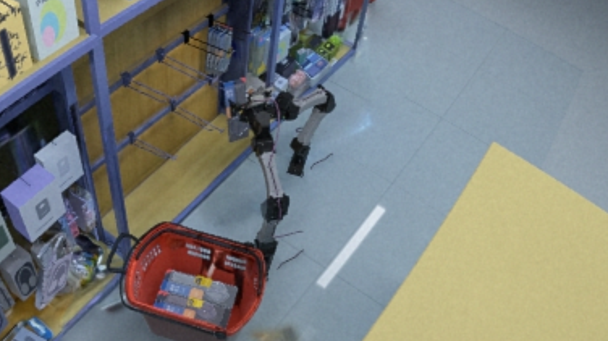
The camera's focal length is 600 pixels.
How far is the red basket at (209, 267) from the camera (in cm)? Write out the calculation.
True span ≈ 44.1 cm
Edge pixels: (167, 337), (199, 231)
Span in the image = √((199 - 167)² + (337 - 231)²) = 111 px
Depth = focal length · true span / span in the image = 600 · 44.1 / 111 = 238.4 cm
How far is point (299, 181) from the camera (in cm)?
290.8
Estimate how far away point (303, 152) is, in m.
2.86
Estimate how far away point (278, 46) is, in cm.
271.7
